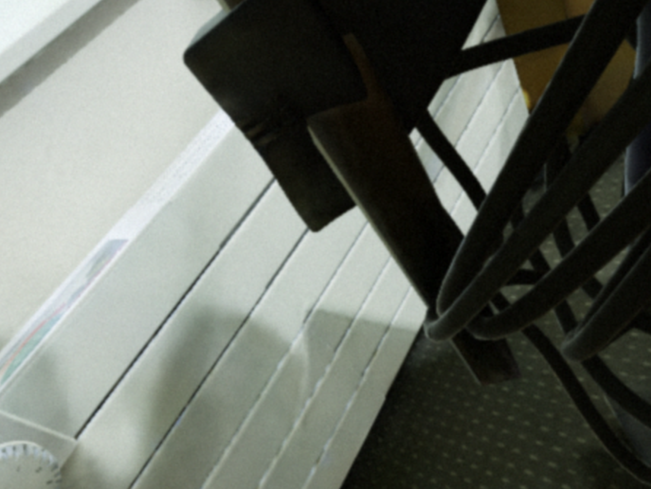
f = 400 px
depth of the surface at (x=191, y=197) - 41.8cm.
the surface at (x=18, y=28)/the surface at (x=59, y=82) farther from lens - The surface at (x=18, y=28).
depth difference (the surface at (x=51, y=189) farther than the surface at (x=135, y=243)) - 6.9cm.
the surface at (x=368, y=209) z-depth - 10.7cm.
the surface at (x=180, y=187) z-depth - 41.1cm.
